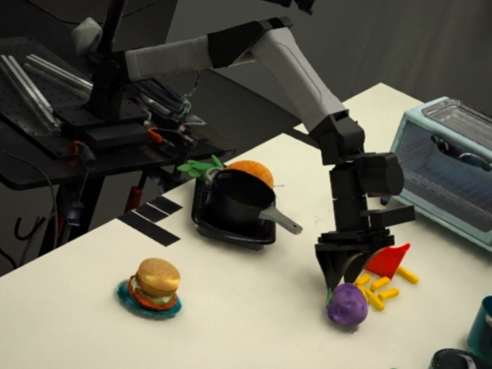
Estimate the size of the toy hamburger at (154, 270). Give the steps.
Real size: about 6.6 cm
Edges: (140, 263), (179, 283)
Apparent size = sqrt((179 - 140)^2 + (283 - 263)^2) = 44 px
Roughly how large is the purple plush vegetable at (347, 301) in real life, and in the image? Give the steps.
Real size: about 7.3 cm
Edges: (347, 282), (347, 325)
Apparent size = 325 - 282 = 43 px
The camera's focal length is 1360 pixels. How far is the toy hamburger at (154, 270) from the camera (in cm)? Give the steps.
Depth = focal length * real size / apparent size = 1360 * 6.6 / 44 = 204.0 cm
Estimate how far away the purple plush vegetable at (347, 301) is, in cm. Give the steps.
Depth = focal length * real size / apparent size = 1360 * 7.3 / 43 = 230.9 cm
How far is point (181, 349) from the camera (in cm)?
202.6
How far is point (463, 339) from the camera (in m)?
2.31
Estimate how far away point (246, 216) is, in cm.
234.1
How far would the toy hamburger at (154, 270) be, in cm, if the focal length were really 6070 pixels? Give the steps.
Depth = focal length * real size / apparent size = 6070 * 6.6 / 44 = 910.5 cm
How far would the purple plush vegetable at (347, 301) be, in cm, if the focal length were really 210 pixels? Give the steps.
Depth = focal length * real size / apparent size = 210 * 7.3 / 43 = 35.7 cm
